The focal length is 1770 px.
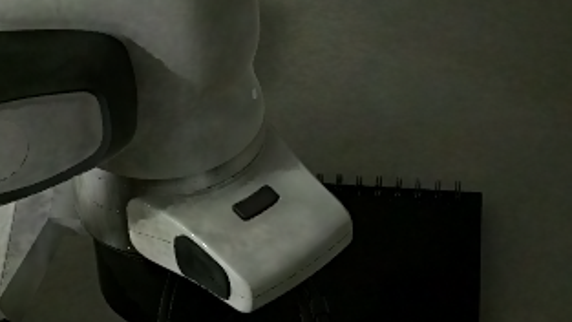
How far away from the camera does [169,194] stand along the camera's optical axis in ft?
2.445

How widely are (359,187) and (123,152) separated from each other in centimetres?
41.2

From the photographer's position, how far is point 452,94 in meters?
1.236

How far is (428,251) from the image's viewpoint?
1.085 m

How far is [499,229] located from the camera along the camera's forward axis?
113.0 cm

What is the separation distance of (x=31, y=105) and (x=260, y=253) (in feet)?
0.406

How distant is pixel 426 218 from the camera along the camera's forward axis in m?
1.108

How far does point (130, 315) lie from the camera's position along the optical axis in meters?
0.809

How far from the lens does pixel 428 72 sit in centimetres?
125.5

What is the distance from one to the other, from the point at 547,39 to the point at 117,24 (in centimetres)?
65.3

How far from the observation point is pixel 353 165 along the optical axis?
117.9 cm

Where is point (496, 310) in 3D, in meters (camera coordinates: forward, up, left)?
(1.076, -0.090, -0.127)

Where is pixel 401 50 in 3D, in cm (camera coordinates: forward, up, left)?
(127.5, 8.0, -8.3)

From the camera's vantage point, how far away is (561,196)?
3.784 feet

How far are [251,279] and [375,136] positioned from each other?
483 millimetres

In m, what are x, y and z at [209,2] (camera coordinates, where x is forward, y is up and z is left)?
(0.691, 0.062, 0.030)

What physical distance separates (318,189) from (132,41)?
11.9cm

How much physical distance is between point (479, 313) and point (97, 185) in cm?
38.6
